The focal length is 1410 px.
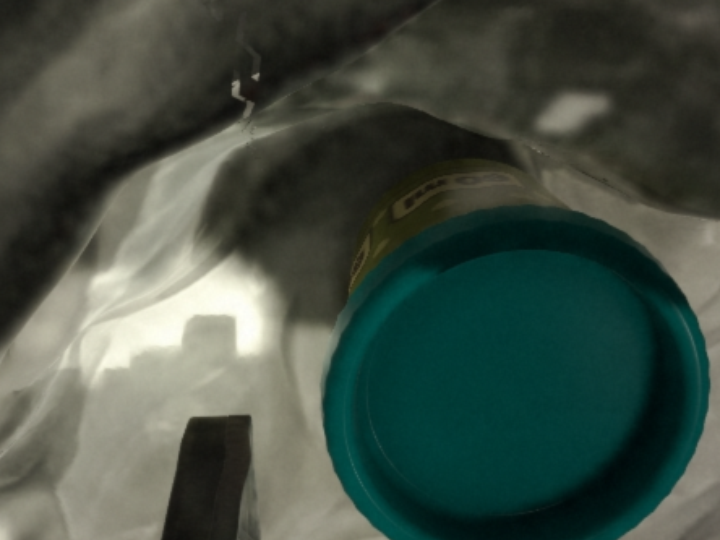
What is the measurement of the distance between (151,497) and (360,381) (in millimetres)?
63

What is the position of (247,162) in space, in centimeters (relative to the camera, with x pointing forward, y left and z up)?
(20.7, 1.7, 1.6)

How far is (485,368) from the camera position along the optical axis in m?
0.186

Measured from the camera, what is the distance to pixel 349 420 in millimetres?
180

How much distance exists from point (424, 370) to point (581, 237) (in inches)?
1.12

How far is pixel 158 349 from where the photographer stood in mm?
229

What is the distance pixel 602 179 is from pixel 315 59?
93 millimetres

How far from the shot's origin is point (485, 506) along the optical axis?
0.194m

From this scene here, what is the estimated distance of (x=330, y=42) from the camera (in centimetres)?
12.6

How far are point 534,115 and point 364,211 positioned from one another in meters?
0.051

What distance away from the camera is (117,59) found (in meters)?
0.127

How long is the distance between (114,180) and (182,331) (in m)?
0.106

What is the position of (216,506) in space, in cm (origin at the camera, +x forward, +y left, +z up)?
(13.6, 1.4, -2.3)

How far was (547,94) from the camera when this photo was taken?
0.594 ft

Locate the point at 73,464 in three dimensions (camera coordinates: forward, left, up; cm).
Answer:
(23.1, 4.7, -3.2)

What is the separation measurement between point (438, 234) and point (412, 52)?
24 mm

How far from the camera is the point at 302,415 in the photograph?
230mm

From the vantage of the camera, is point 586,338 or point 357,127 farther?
point 357,127

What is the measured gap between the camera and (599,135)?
0.189 meters
